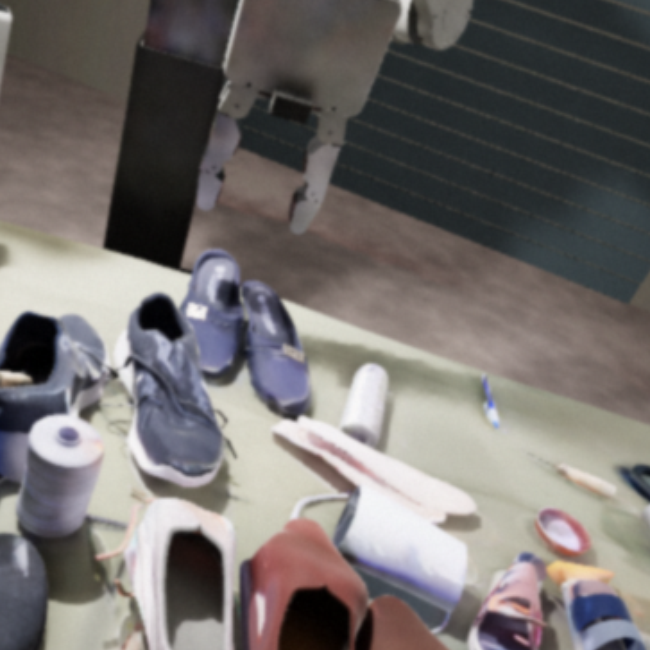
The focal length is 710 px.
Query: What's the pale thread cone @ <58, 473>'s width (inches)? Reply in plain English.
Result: The pale thread cone @ <58, 473>: about 2.3in.
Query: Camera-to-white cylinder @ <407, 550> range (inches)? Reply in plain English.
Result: It's roughly 26.1in from the lens.
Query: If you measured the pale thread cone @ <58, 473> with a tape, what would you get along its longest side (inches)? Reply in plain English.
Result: Best guess, 4.2in.
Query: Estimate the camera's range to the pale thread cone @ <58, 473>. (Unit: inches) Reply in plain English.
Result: The pale thread cone @ <58, 473> sits about 21.6in away.
